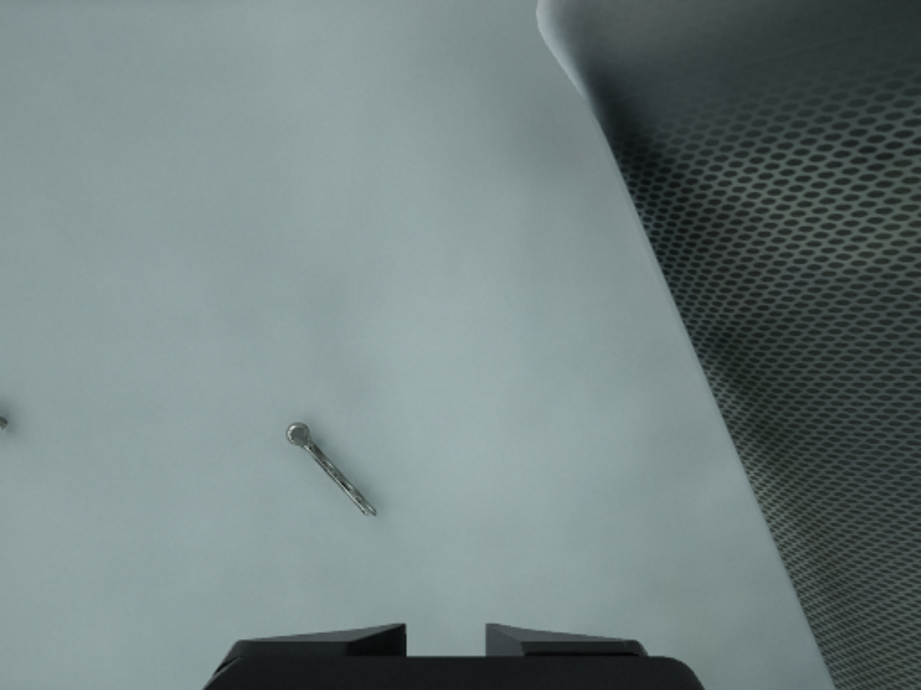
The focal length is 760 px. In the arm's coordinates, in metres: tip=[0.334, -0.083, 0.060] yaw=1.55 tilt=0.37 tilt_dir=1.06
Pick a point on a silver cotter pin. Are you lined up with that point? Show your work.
Silver cotter pin: pixel (353, 496)
Where the gripper would land: (385, 536)
Offset right in the picture ~ -0.010 m
Offset up in the picture ~ 0.017 m
Picture right, in the arm's axes = (cos(yaw), sin(yaw)) = (cos(1.55), sin(1.55)) = (0.021, 1.000)
Picture up, in the arm's axes = (-sin(yaw), cos(yaw)) = (-1.000, 0.021)
Move = offset right * picture right + offset up * picture up = -0.010 * (0.021, 1.000) + 0.017 * (-1.000, 0.021) = (-0.017, -0.010) m
Goal = tip + move = (0.334, -0.083) + (-0.017, -0.010) = (0.317, -0.093) m
Distance to move = sqrt((-0.017)**2 + (-0.010)**2) = 0.01972 m
Lined up (within 0.02 m)? 0.01972 < 0.02, so yes
